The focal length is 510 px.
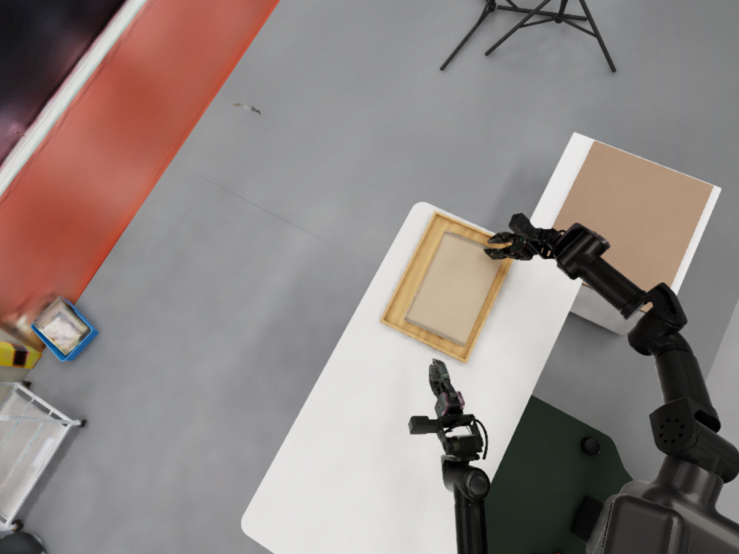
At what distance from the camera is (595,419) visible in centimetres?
224.2

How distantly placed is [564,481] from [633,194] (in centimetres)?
113.3

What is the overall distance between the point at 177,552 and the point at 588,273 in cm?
212.9

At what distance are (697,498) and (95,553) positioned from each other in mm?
2463

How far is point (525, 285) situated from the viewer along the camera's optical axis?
1.64m

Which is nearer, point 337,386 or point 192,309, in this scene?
point 337,386

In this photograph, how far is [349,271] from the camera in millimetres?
2540

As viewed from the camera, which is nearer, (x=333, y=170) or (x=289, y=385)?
(x=289, y=385)

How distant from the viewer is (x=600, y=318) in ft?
7.38

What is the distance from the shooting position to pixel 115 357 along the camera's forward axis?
2.55m

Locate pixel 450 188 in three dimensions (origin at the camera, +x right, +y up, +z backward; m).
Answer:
(0.416, 0.459, -2.599)

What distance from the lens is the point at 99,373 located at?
253.6cm

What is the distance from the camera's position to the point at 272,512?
1527mm

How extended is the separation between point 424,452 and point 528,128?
1834 mm

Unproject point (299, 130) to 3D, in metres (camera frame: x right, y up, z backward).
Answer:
(-0.392, 0.815, -2.785)

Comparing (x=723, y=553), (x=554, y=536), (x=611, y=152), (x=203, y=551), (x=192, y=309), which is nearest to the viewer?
(x=723, y=553)

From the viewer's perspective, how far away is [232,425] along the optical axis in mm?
2399
